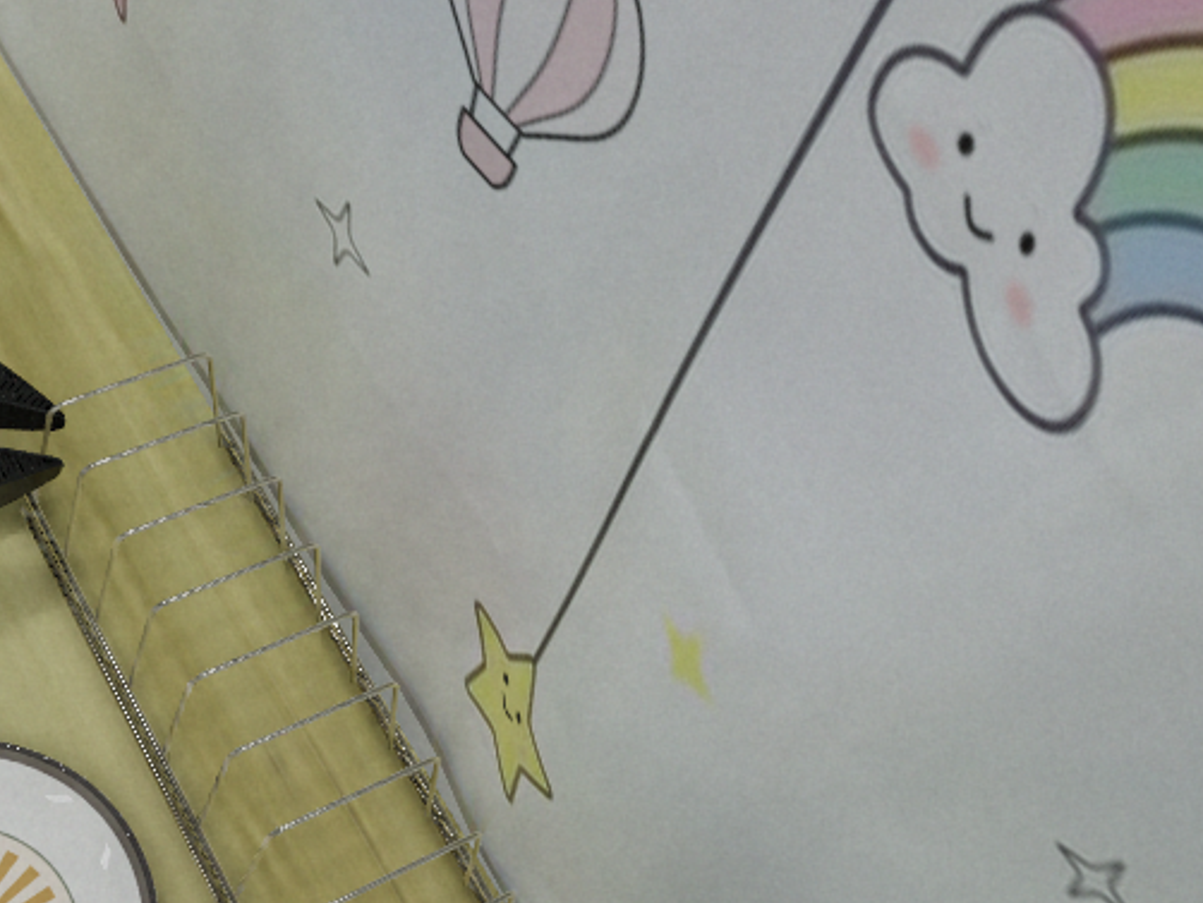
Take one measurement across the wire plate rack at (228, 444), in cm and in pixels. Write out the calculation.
Real size ≈ 11.2 cm
Edge pixels: (139, 751), (356, 643)
Apparent size = sqrt((356 - 139)^2 + (751 - 643)^2) = 242 px
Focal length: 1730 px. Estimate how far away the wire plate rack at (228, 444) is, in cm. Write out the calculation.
Distance = focal length * real size / apparent size = 1730 * 11.2 / 242 = 80.1 cm
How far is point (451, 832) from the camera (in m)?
0.79
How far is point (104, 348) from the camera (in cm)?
90.5
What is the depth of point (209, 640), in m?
0.83
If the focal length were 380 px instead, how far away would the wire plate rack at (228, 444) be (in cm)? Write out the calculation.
Distance = focal length * real size / apparent size = 380 * 11.2 / 242 = 17.6 cm
